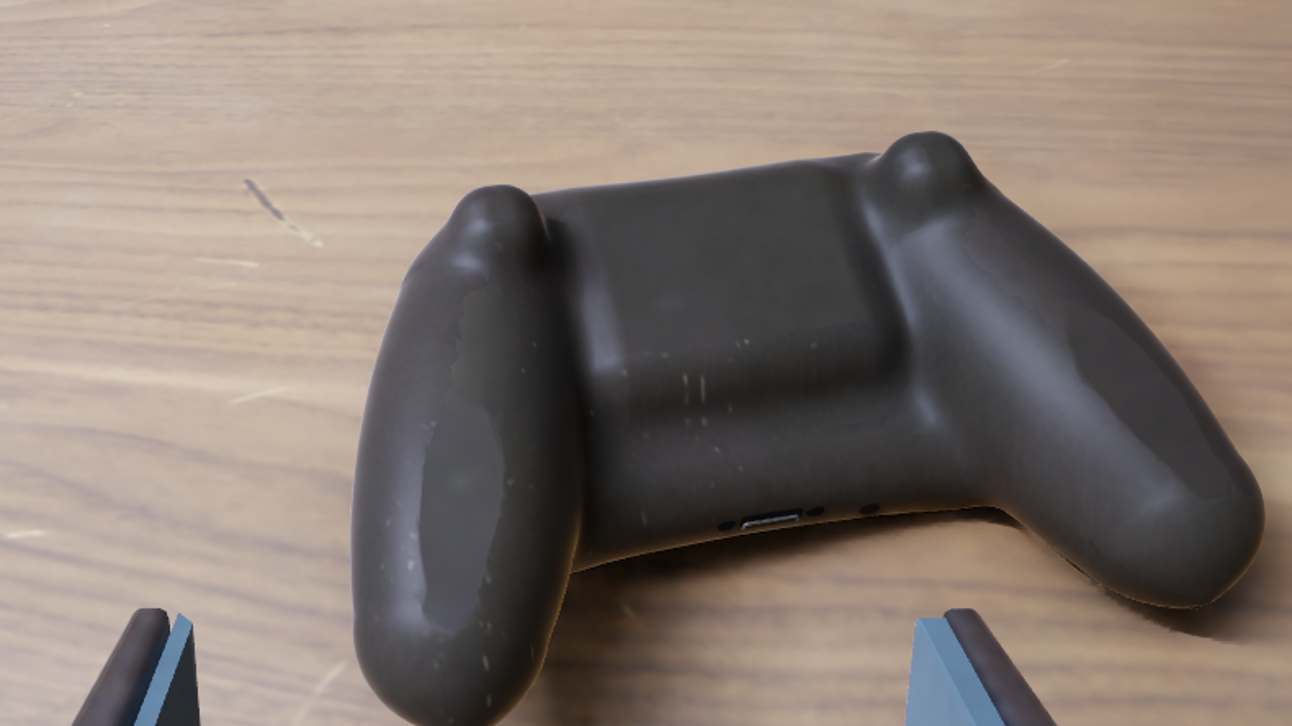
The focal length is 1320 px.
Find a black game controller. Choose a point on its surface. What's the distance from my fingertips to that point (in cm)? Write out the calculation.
Where the fingertips would meet: at (554, 698), depth ≈ 14.6 cm
Black game controller: at (779, 309), depth ≈ 25.5 cm
Forward = object depth - fingertip depth = 25.5 - 14.6 = 10.9 cm
Right of the fingertips ≈ 4.8 cm
Down from the fingertips ≈ -3.4 cm
Distance = √(forward² + right² + down²) = √(10.9² + 4.8² + (-3.4)²) = 12.4 cm
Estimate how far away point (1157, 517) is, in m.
0.224
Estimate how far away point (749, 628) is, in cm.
25.6
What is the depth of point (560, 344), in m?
0.246
